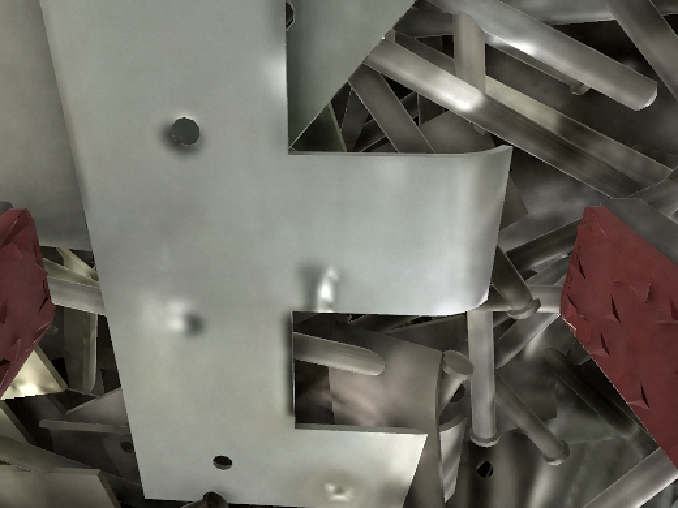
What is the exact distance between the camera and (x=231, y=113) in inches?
2.40

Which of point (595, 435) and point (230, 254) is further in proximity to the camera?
point (595, 435)

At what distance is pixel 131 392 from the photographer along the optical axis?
8.1 centimetres

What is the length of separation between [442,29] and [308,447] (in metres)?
0.063

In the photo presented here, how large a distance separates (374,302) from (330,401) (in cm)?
2.8

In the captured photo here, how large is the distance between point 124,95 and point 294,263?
0.028m

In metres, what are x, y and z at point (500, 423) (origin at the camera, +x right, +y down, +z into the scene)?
(0.030, 0.032, 0.107)

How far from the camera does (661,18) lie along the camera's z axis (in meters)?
0.067

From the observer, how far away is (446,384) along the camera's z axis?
0.084 metres

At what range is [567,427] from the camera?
0.366 ft

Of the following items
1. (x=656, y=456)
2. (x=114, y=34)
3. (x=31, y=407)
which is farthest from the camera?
(x=31, y=407)

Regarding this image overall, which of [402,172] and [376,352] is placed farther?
[376,352]

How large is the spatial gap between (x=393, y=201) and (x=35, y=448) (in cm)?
7.7

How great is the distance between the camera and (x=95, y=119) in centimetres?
6.1

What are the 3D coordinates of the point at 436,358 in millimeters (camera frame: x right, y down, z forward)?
(14, 15, 82)

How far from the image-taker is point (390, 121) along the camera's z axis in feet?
0.232

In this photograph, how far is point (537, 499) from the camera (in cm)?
11.2
